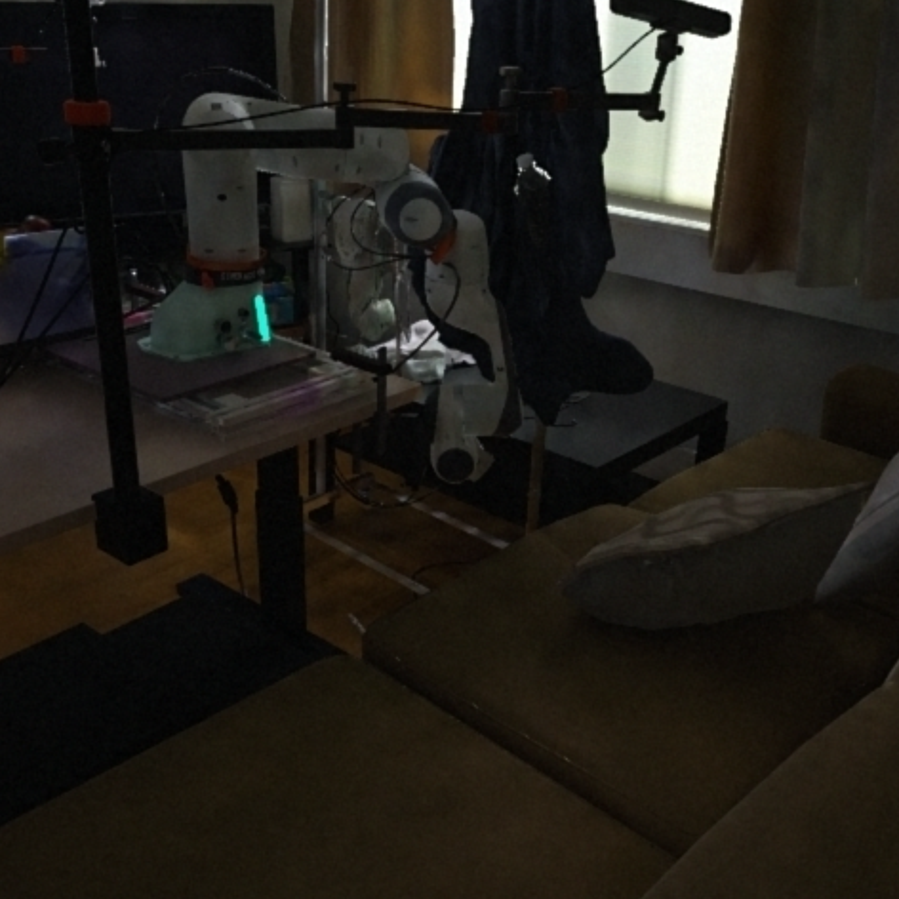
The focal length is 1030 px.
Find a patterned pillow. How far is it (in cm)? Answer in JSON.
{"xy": [684, 587], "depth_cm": 127.9}
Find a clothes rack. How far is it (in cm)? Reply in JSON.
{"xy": [320, 98], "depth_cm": 228.4}
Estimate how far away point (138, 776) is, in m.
1.23
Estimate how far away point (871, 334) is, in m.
2.55
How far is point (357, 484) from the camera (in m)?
2.75
